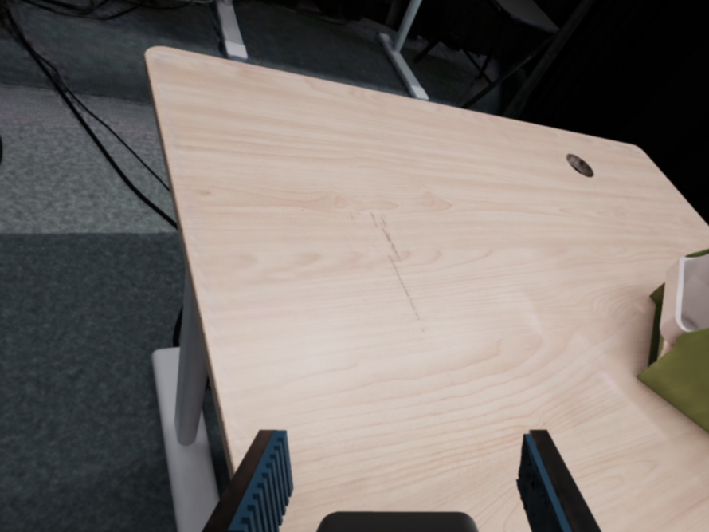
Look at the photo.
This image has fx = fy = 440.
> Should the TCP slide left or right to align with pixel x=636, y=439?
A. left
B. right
B. right
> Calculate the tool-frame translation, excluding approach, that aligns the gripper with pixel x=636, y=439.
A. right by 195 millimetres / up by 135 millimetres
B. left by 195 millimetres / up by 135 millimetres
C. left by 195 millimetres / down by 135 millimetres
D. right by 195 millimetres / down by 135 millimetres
D. right by 195 millimetres / down by 135 millimetres
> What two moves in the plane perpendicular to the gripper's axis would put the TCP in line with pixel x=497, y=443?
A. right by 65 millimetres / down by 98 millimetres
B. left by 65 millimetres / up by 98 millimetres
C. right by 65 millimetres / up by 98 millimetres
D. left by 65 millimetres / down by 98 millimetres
A. right by 65 millimetres / down by 98 millimetres
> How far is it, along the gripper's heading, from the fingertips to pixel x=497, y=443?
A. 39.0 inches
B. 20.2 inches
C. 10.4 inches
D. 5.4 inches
D. 5.4 inches
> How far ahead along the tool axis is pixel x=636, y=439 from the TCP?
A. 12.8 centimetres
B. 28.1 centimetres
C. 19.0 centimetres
C. 19.0 centimetres
